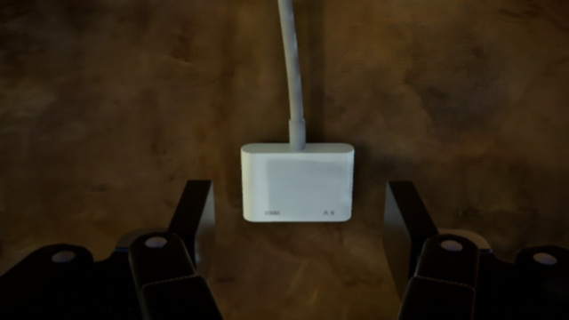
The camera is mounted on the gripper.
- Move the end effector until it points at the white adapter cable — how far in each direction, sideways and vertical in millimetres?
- 8 mm right and 2 mm up
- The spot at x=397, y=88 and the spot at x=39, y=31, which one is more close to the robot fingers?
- the spot at x=397, y=88
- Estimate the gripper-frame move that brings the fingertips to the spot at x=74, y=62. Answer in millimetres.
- 70 mm left, 40 mm up and 21 mm forward
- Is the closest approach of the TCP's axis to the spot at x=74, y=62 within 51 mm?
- no
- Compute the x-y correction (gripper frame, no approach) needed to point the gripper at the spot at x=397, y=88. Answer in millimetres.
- 33 mm right and 30 mm up
